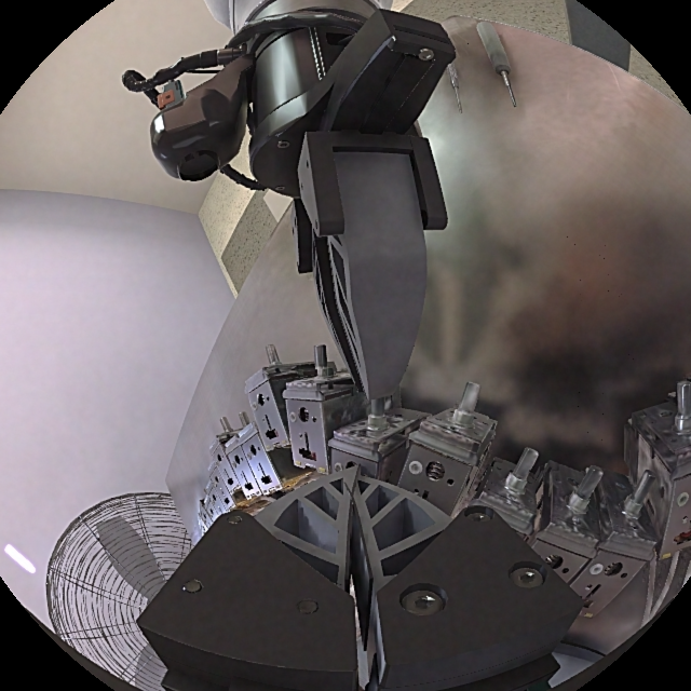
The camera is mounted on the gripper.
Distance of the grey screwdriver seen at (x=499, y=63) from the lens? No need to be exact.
4 in
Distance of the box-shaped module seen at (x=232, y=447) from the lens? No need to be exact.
6 in
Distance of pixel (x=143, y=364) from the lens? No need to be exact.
45 in
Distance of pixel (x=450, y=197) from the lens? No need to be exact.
5 in
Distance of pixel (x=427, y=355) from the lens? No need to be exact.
6 in
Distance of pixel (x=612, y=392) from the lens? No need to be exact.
4 in
